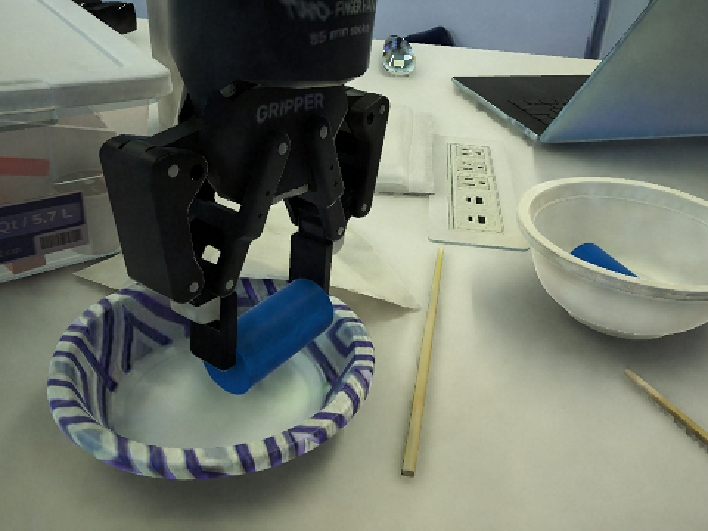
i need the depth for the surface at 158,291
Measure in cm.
25.3 cm
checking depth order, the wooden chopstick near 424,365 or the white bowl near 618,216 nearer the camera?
the wooden chopstick
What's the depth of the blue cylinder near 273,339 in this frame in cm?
30.5 cm
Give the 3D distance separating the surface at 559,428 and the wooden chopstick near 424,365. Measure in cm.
7.9 cm
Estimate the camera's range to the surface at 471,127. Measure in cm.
75.7 cm
